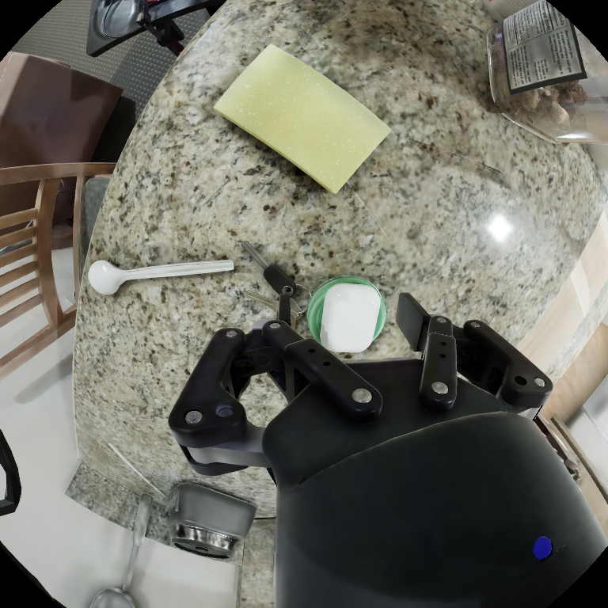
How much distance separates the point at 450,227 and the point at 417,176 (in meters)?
0.06

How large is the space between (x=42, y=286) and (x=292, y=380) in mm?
783

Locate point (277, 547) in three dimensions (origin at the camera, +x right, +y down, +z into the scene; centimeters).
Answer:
(-0.6, 5.2, 4.0)

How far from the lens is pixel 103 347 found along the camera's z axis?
0.851ft

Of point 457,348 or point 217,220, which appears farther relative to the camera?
point 217,220

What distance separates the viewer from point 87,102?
1.940 feet

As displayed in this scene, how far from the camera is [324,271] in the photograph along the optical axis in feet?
0.75

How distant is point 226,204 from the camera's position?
20.1cm

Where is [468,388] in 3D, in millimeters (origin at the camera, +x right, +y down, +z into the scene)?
(58, 30, 79)

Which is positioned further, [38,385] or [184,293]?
[38,385]

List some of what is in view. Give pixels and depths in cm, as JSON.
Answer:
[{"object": "keys", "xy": [272, 271], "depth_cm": 21.8}, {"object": "grey round appliance", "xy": [203, 516], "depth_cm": 33.8}, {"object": "grey long handled utensil", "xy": [140, 525], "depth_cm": 36.4}, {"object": "white plastic spoon", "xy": [109, 279], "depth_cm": 21.2}, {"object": "wooden chair", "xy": [87, 190], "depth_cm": 47.1}, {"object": "yellow sponge", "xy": [283, 116], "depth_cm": 15.5}]

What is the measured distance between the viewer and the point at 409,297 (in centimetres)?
15.2

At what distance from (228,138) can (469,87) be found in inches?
8.66

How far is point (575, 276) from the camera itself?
32.6cm

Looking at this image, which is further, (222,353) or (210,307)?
(210,307)

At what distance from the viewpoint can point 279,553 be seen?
0.123ft

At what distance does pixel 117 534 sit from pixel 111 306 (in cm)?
57.0

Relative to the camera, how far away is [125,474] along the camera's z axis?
1.320 ft
